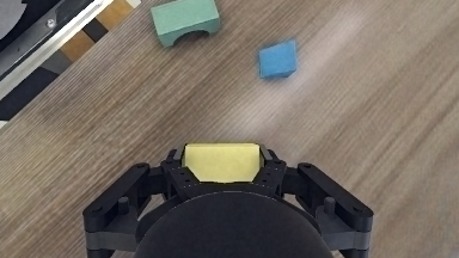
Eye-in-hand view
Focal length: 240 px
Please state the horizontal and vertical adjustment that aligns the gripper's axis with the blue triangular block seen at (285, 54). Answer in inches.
right 2.4 in, up 3.4 in
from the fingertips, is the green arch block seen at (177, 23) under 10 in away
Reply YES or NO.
YES
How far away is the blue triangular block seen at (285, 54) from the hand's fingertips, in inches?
4.4 in
